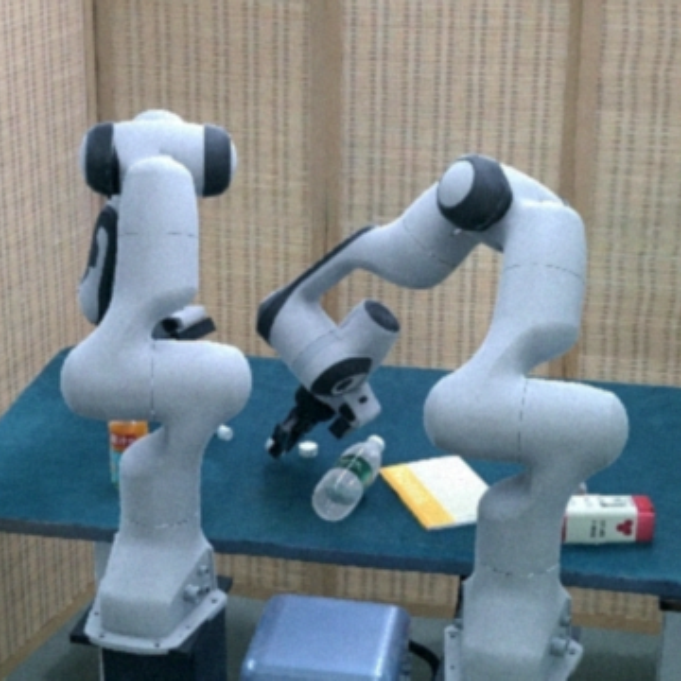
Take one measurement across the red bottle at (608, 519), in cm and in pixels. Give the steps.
Physical size ~ 7.2 cm
Edges: (608, 495), (608, 542)
Size in pixels = 542 - 495 = 47 px
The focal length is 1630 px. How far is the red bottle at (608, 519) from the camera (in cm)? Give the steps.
Depth = focal length * physical size / size in pixels = 1630 * 7.2 / 47 = 249.7 cm
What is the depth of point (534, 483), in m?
2.055
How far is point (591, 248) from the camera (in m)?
3.224
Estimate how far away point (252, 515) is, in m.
2.559
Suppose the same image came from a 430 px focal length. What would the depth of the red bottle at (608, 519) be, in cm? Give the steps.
Depth = focal length * physical size / size in pixels = 430 * 7.2 / 47 = 65.9 cm
